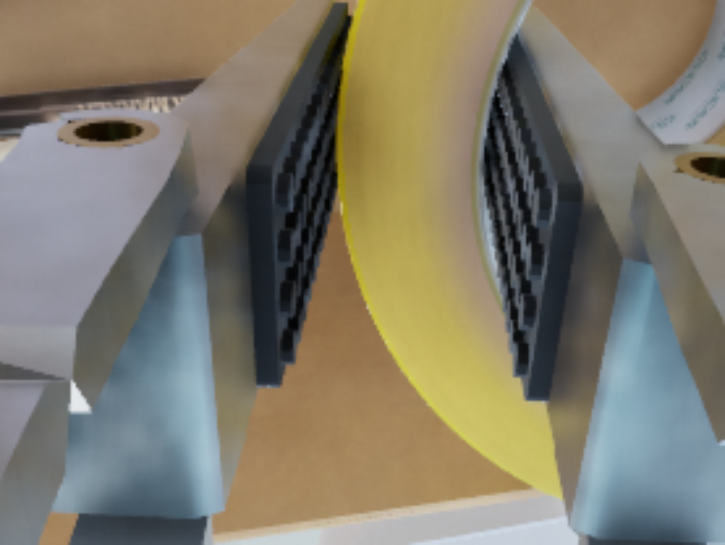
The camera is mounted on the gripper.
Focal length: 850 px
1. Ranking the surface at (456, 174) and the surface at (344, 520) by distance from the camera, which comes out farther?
The surface at (344, 520) is further away.
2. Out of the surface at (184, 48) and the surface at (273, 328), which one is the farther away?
It would be the surface at (184, 48).
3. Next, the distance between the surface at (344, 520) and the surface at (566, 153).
About 141mm apart.
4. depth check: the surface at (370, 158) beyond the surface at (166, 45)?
Nope.
